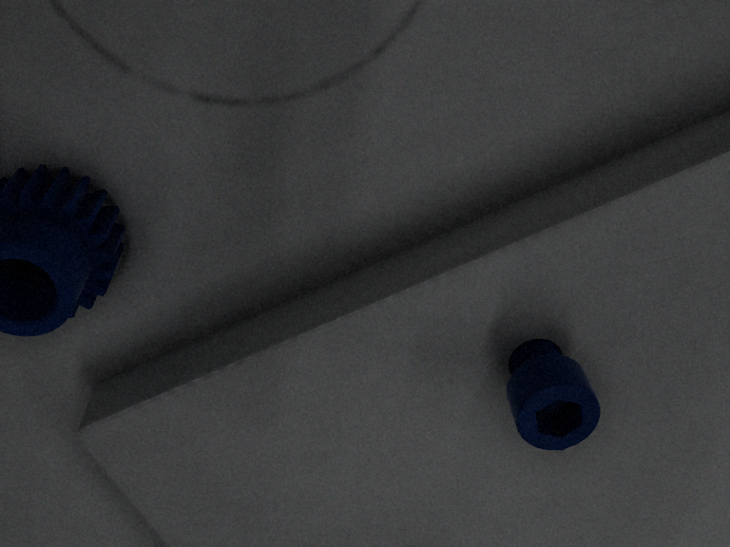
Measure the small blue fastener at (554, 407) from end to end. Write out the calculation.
Actual span ≈ 1.8 cm
Opposite edges: (524, 342), (572, 446)
Span in the image = √((572 - 524)² + (446 - 342)²) = 115 px
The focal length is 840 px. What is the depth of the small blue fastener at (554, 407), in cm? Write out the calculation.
Distance = focal length × actual span / span in the image = 840 × 1.8 / 115 = 13.1 cm
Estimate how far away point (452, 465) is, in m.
0.150
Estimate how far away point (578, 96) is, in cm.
13.3
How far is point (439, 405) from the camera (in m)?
0.143
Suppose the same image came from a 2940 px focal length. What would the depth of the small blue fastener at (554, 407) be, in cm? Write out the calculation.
Distance = focal length × actual span / span in the image = 2940 × 1.8 / 115 = 46.0 cm
